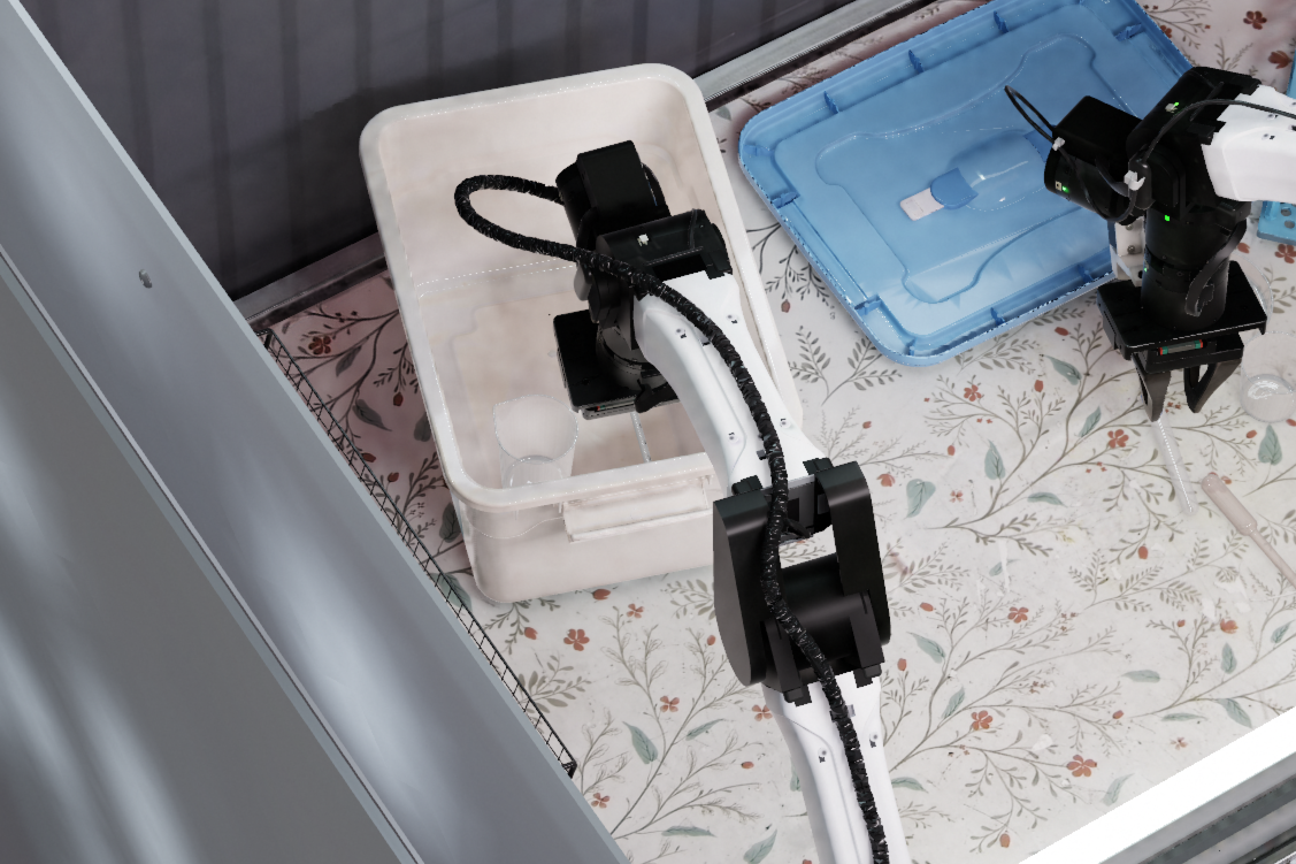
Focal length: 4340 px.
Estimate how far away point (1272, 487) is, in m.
3.020
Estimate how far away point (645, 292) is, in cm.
264.3
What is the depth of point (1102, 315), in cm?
308.5
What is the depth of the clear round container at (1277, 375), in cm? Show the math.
Real span ≈ 6.3 cm
Edges: (1274, 421), (1280, 331)
Span in pixels = √((1280 − 1274)² + (421 − 331)²) = 90 px
Depth = focal length × real span / span in pixels = 4340 × 6.3 / 90 = 303.8 cm
